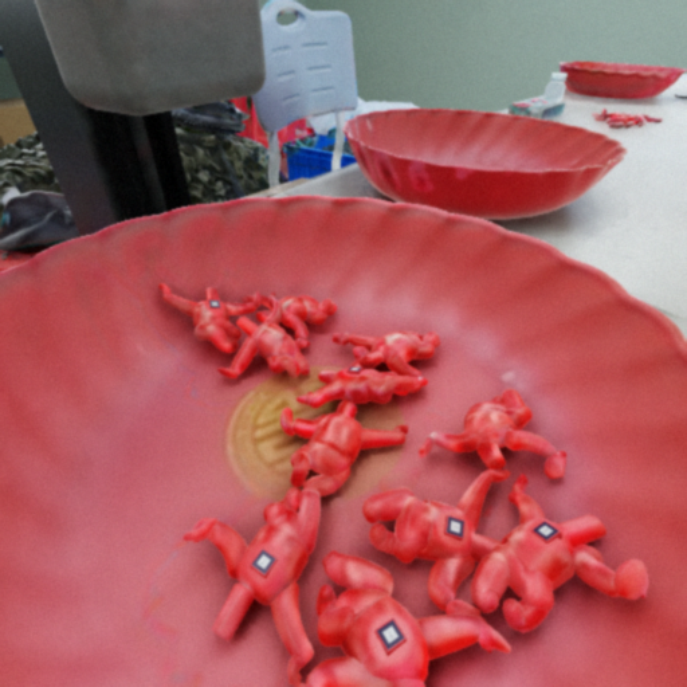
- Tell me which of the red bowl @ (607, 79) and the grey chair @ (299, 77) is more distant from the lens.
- The grey chair.
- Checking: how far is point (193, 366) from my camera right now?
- 7.6 inches.
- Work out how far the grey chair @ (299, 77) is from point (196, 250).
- 39.6 inches.
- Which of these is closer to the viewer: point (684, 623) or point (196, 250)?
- Point (684, 623).
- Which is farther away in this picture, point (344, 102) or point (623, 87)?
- Point (344, 102).
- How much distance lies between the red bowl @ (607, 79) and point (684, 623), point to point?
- 42.2 inches.
